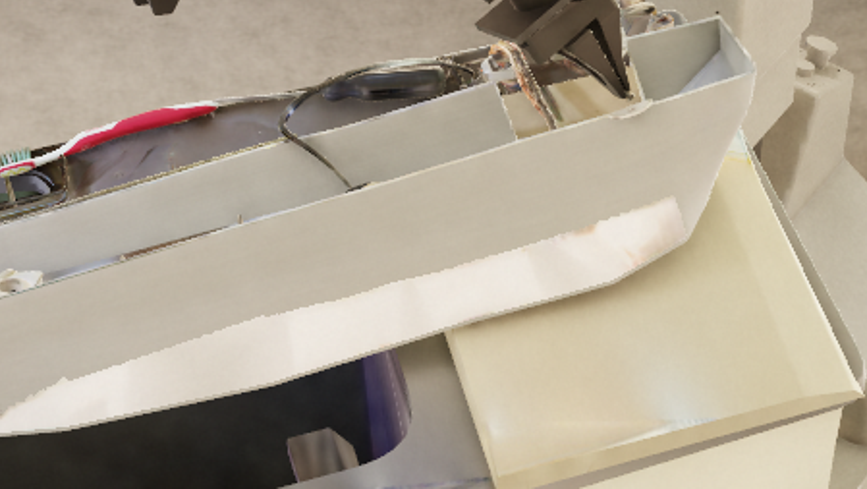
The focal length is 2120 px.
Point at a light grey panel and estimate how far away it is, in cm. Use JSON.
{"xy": [450, 227], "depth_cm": 146.9}
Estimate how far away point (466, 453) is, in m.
1.464
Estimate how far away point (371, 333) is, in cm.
147.6
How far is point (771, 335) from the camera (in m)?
1.515
